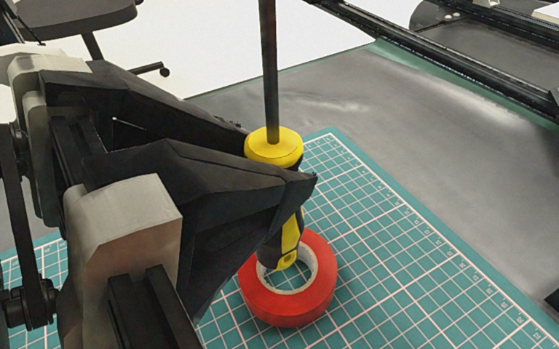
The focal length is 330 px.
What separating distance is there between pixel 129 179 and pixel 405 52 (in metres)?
0.438

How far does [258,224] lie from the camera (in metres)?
0.117

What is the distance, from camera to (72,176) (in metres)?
0.077

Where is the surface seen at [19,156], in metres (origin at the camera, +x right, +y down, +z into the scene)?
(-0.061, -0.004, 0.076)

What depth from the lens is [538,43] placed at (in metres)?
0.441

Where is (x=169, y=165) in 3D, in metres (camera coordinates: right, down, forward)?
(-0.024, -0.002, 0.072)

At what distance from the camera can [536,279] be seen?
0.207 metres

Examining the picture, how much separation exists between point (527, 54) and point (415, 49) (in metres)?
0.146

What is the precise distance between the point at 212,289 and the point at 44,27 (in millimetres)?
1543

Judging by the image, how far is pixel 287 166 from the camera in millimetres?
120

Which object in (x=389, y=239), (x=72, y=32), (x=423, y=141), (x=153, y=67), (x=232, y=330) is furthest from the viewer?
(x=153, y=67)

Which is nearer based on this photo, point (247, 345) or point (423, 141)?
point (247, 345)

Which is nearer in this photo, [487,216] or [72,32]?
[487,216]

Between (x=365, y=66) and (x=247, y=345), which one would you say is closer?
(x=247, y=345)

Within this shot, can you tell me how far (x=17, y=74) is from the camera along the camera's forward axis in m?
0.090

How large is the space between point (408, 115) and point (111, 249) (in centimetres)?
32.8

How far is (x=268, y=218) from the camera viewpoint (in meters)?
0.117

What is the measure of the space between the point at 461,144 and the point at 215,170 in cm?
28.7

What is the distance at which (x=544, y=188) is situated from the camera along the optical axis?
0.259 metres

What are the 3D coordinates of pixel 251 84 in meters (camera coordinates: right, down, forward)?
(-0.033, -0.106, 0.385)

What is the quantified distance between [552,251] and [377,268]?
122 mm

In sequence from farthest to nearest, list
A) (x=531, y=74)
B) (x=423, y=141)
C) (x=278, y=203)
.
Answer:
(x=531, y=74), (x=423, y=141), (x=278, y=203)

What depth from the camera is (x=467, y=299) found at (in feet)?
0.647
